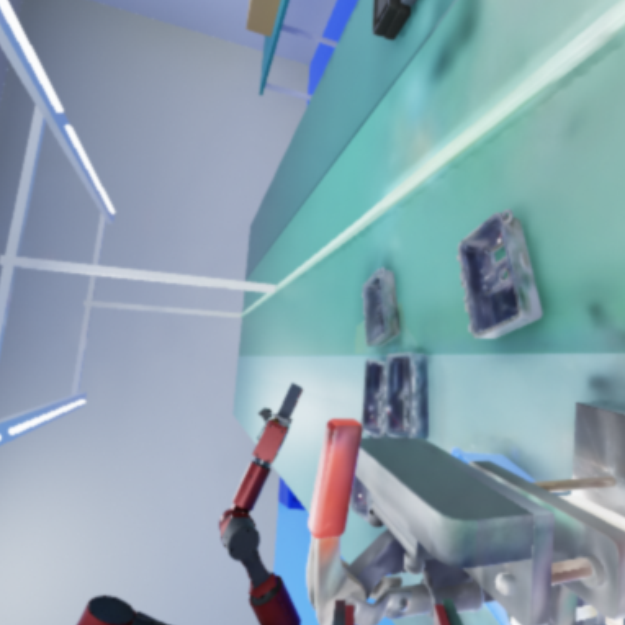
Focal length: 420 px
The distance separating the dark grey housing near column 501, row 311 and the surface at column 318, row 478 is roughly 38 cm.
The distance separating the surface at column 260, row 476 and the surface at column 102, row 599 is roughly 33 cm.
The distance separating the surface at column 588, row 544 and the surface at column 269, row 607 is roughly 81 cm.
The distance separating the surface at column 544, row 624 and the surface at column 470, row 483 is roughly 6 cm.
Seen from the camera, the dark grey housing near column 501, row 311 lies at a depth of 51 cm.
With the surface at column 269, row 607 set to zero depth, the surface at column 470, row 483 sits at -63 cm.
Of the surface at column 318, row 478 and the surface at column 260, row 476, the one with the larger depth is the surface at column 260, row 476.
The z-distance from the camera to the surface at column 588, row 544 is 22 cm.
